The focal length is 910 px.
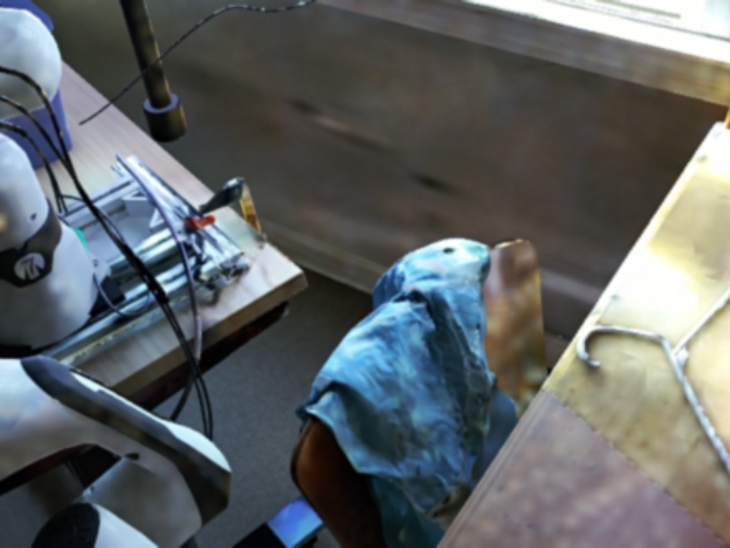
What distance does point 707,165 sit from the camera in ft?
4.034

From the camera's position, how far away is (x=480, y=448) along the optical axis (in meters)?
1.025

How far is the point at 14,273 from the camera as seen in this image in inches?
39.71

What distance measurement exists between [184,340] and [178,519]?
0.250m

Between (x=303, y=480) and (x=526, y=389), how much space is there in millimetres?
400

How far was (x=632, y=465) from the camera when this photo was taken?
90.5 centimetres

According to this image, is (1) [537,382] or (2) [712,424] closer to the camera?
(2) [712,424]

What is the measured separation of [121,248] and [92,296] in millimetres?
196

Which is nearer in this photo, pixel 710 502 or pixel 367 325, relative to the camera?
pixel 710 502

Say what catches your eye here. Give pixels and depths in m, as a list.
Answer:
- white clothes hanger (682, 354): 0.992 m

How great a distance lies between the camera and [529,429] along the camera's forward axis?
0.947 m

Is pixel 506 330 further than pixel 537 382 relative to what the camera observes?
No

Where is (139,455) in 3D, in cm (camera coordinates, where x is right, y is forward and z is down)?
(-18.8, 76.1, 15.1)

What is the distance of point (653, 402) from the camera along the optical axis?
957 millimetres

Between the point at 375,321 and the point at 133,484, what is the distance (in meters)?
0.316

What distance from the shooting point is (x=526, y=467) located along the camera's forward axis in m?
0.914

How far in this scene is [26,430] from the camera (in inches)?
26.26

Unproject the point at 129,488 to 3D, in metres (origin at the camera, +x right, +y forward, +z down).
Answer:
(-0.207, 0.804, 0.189)
